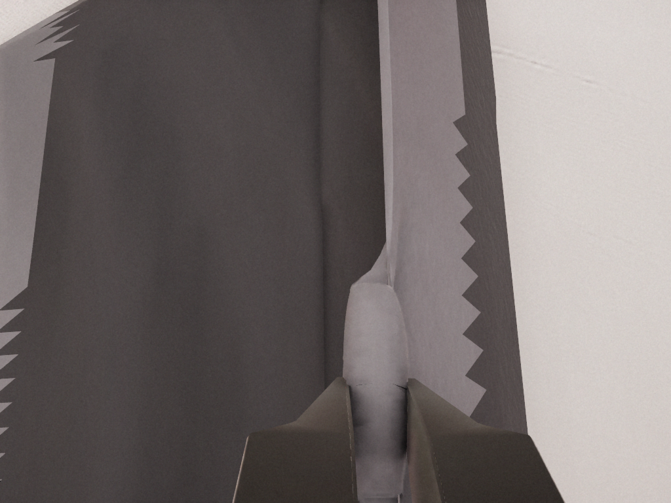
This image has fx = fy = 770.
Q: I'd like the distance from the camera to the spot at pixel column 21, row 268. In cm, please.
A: around 31.4 cm
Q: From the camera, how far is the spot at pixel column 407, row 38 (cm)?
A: around 17.4 cm
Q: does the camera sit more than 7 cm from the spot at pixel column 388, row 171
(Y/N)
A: Y
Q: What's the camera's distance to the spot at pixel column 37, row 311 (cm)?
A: around 30.4 cm
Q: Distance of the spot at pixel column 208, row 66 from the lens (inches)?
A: around 13.4 in
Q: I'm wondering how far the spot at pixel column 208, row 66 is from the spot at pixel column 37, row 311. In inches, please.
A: around 5.0 in
